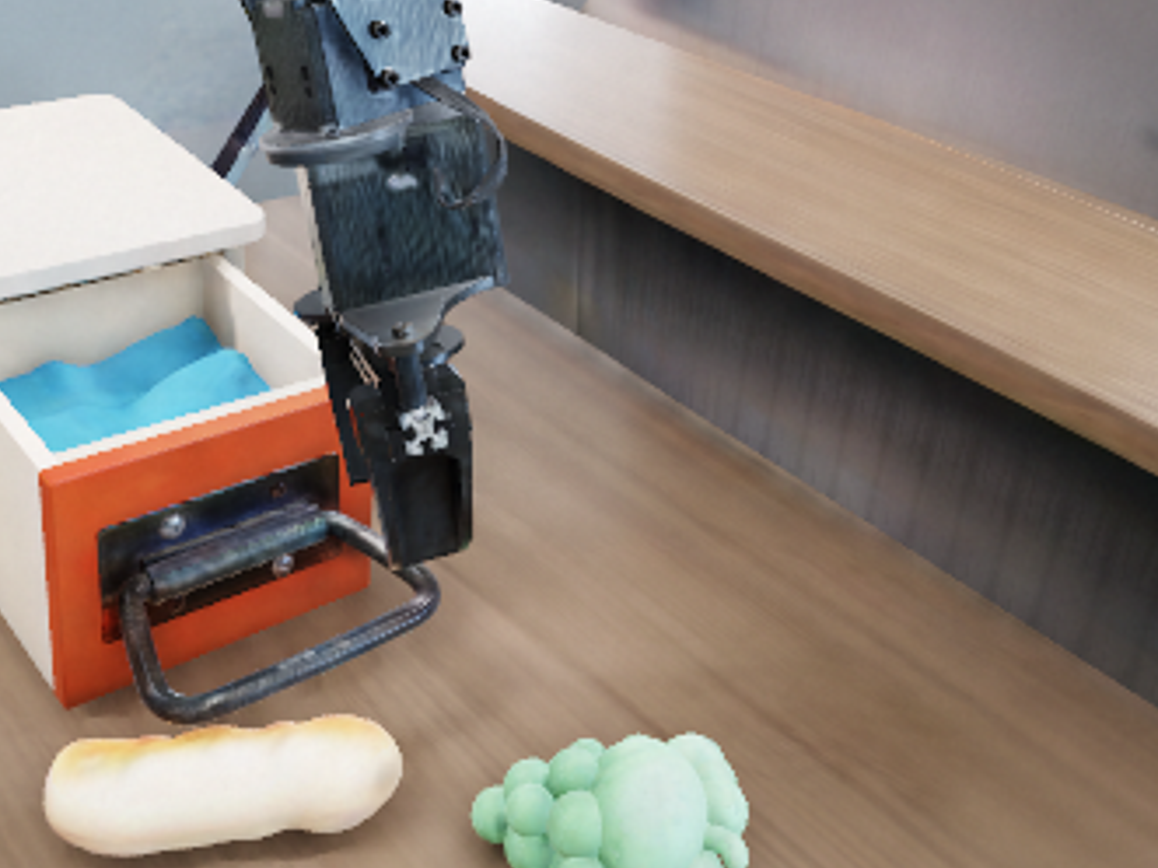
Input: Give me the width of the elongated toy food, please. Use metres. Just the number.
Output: 0.031
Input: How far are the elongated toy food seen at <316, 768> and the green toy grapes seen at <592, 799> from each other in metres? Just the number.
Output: 0.080
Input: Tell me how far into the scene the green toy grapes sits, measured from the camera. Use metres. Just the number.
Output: 0.414
